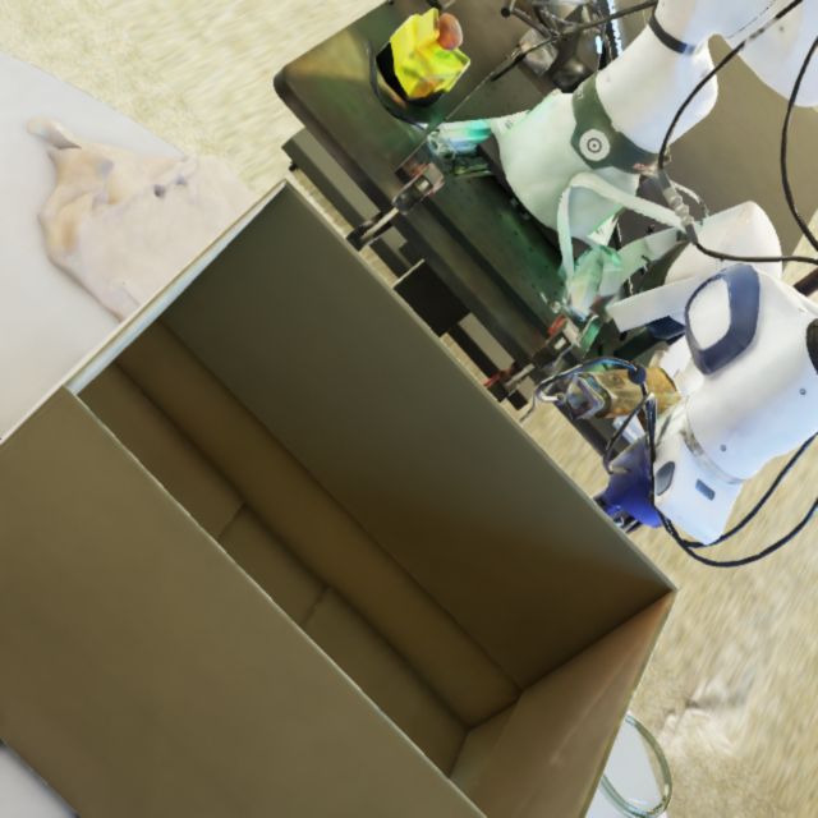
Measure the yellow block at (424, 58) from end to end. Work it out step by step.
Physical span ≈ 10.4 cm
Edges: (393, 90), (459, 24)
Span in the image = √((459 - 393)² + (90 - 24)²) = 93 px
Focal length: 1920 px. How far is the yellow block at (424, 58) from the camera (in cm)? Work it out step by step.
Distance = focal length × physical span / span in the image = 1920 × 10.4 / 93 = 214.7 cm
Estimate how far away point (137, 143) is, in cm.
182.9
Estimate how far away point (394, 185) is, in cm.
206.2
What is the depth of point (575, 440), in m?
3.464
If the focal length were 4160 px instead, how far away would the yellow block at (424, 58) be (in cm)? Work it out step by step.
Distance = focal length × physical span / span in the image = 4160 × 10.4 / 93 = 465.2 cm
